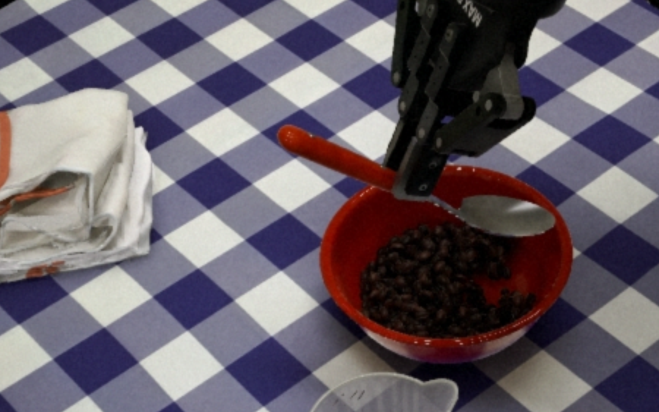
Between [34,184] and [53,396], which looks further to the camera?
[34,184]

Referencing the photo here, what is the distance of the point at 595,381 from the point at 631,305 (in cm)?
7.1

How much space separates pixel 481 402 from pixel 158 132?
1.199 feet

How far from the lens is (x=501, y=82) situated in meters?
0.684

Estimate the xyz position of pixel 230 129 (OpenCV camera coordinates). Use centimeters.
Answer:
(-7.7, -6.0, 110.4)

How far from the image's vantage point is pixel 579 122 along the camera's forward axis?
1.075 m

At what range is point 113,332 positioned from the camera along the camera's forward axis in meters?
0.961

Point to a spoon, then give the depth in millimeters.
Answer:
(538, 222), 823 millimeters

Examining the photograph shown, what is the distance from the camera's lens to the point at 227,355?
0.937m

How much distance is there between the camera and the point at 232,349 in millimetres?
940

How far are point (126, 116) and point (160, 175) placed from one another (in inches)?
2.01

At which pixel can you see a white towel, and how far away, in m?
(66, 148), 1.007 m

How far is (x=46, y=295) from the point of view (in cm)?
99.1

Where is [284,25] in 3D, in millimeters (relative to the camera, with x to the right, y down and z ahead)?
(-38, -153, 1196)

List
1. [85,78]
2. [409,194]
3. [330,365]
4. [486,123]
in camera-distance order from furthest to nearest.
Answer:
[85,78] > [330,365] > [409,194] > [486,123]

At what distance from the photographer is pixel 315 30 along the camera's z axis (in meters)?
1.188

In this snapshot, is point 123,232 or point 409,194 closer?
point 409,194

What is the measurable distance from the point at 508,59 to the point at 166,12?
0.589m

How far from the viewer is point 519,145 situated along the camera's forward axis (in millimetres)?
1061
